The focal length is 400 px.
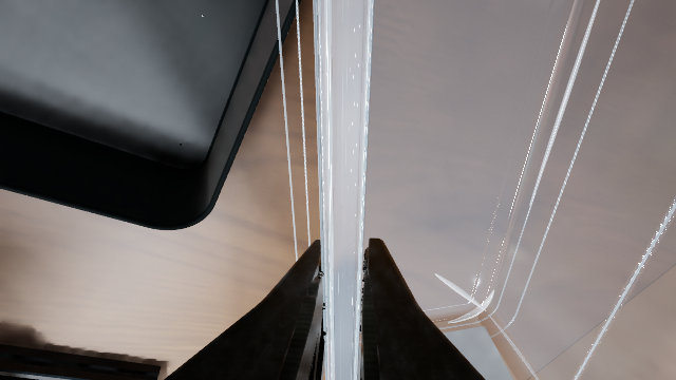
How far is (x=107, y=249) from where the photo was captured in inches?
10.12

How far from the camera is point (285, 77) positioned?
20.5 centimetres

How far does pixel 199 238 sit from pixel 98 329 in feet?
0.40

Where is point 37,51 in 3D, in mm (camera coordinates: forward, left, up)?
(182, 137, 63)

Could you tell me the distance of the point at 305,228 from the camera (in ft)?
0.87

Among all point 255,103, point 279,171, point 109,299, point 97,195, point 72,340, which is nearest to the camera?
point 255,103

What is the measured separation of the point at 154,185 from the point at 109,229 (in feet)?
0.21

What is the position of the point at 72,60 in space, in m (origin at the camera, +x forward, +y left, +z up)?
(0.186, 0.124, 0.060)

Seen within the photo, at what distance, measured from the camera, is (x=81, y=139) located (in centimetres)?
20.9

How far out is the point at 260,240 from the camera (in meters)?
0.27

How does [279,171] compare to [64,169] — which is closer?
[64,169]

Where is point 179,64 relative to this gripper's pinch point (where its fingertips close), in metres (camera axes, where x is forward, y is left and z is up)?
(0.095, 0.078, 0.079)

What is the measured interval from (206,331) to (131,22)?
9.10 inches

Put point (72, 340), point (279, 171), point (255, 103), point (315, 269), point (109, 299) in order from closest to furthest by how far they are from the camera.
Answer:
point (315, 269) < point (255, 103) < point (279, 171) < point (109, 299) < point (72, 340)

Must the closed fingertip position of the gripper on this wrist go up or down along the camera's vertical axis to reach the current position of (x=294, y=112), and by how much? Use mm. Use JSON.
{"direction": "up", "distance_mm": 60}

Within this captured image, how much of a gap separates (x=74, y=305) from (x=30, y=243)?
0.06 meters

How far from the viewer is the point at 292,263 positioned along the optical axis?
0.28 meters

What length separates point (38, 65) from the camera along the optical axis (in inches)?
7.32

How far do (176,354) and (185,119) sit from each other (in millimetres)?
214

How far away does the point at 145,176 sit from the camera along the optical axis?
213mm

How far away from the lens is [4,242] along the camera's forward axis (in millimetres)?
245

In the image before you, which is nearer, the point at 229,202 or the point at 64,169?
the point at 64,169

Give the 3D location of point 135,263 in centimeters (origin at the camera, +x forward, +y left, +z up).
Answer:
(26.6, 13.4, -4.9)

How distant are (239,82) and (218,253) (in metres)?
0.12

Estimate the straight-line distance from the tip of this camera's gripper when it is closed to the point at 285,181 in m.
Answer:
0.15

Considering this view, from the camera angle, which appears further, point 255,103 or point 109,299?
point 109,299

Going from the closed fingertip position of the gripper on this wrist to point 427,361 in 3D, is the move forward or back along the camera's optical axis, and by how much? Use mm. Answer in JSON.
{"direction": "back", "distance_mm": 50}
